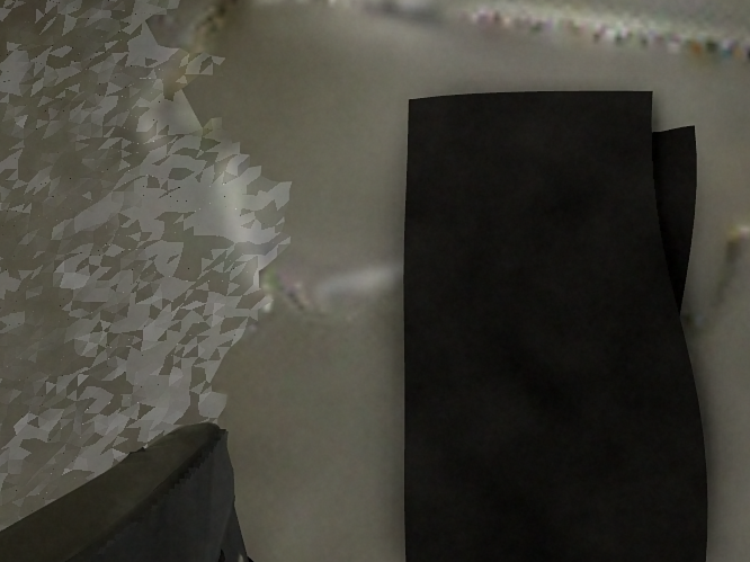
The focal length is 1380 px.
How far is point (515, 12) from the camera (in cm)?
18.0
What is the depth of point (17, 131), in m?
0.177
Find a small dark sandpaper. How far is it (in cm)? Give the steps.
Pixel: (560, 353)
Opposite edges: (404, 333), (683, 330)
Apparent size = sqrt((683 - 404)**2 + (333 - 330)**2) = 279 px
Physical size ~ 3.4 cm
Distance = focal length * physical size / apparent size = 1380 * 3.4 / 279 = 16.8 cm
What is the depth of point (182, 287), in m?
0.174
